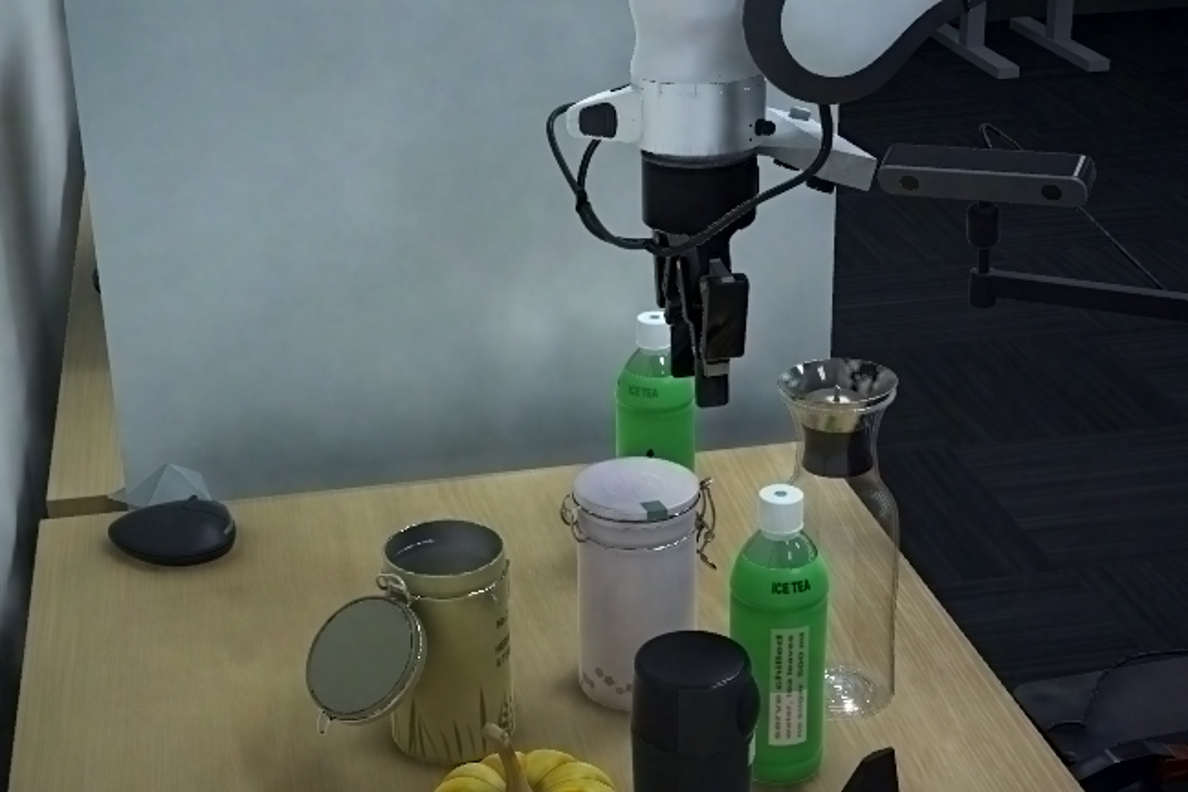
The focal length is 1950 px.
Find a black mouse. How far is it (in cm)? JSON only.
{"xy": [178, 527], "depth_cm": 168.1}
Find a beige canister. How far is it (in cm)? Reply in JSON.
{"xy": [435, 633], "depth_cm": 134.5}
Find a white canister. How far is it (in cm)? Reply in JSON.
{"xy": [629, 574], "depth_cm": 139.5}
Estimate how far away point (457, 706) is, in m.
1.367
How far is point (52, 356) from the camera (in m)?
2.484
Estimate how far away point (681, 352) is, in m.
1.383
